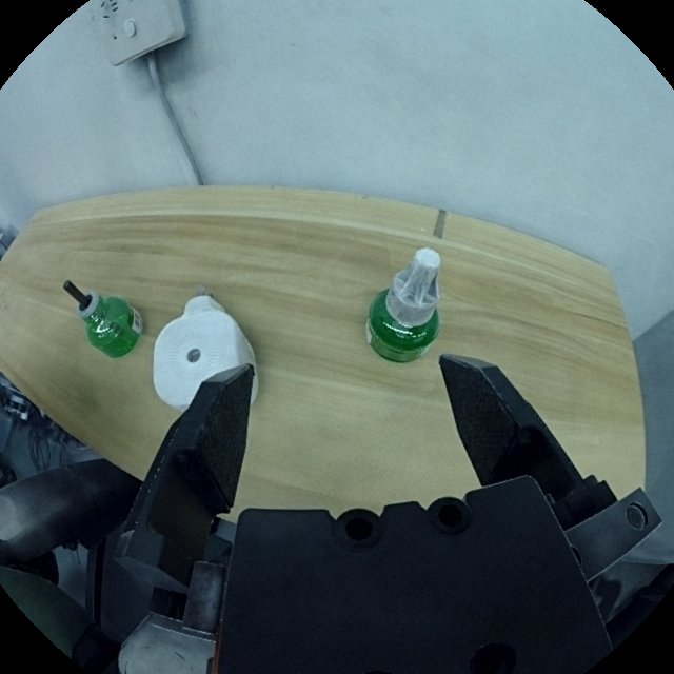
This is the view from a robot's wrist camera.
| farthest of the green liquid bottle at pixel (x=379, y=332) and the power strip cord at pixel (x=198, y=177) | the power strip cord |
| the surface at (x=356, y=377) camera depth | 18.1 centimeters |
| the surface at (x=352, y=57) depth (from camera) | 15.0 centimeters |
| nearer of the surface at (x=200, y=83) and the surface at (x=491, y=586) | the surface at (x=491, y=586) |
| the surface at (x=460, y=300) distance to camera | 20.8 centimeters |
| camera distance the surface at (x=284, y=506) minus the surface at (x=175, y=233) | -9.9 centimeters |
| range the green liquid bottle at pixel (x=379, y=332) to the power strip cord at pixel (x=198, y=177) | 28.6 centimeters |
